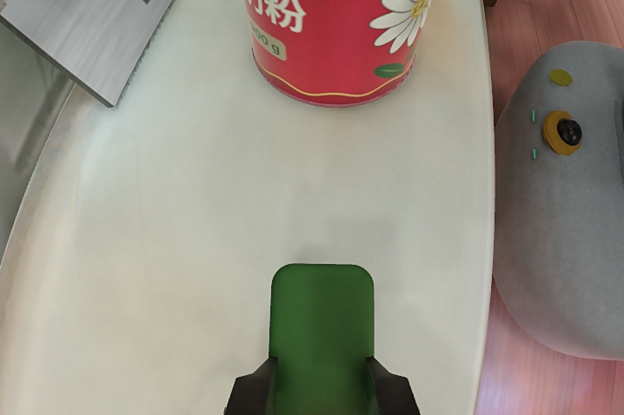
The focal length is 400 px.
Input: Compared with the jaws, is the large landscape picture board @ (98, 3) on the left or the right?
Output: left
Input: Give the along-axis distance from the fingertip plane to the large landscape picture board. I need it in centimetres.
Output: 11.2
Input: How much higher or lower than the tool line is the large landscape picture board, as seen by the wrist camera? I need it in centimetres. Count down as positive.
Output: -20.1
